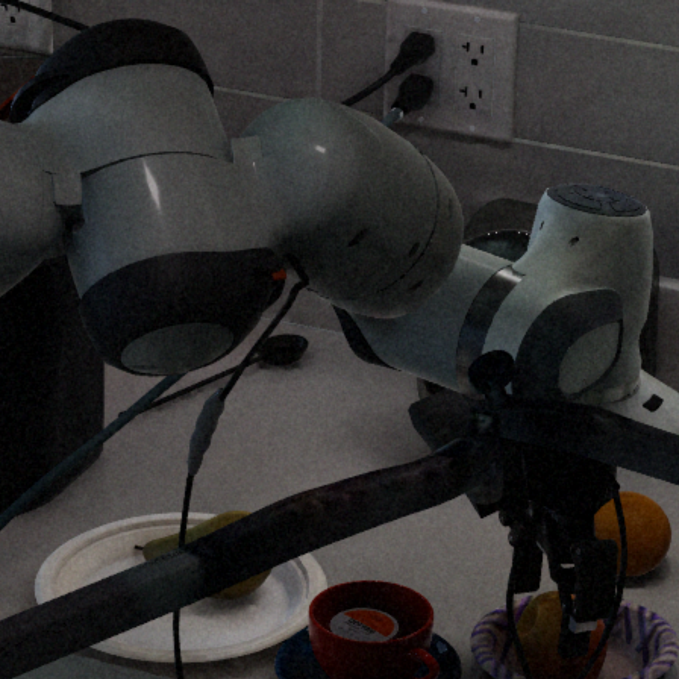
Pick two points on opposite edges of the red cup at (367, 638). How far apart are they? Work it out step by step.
Physical span ≈ 8.9 cm
Edges: (310, 645), (433, 632)
Apparent span = sqrt((433 - 310)^2 + (645 - 632)^2) = 124 px
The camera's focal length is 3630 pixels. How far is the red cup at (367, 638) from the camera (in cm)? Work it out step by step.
Depth = focal length * physical span / apparent span = 3630 * 8.9 / 124 = 260.5 cm
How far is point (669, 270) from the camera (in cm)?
303.0
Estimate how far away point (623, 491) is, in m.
2.82
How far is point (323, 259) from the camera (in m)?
2.18
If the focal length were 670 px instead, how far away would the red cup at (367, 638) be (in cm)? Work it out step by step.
Depth = focal length * physical span / apparent span = 670 * 8.9 / 124 = 48.1 cm
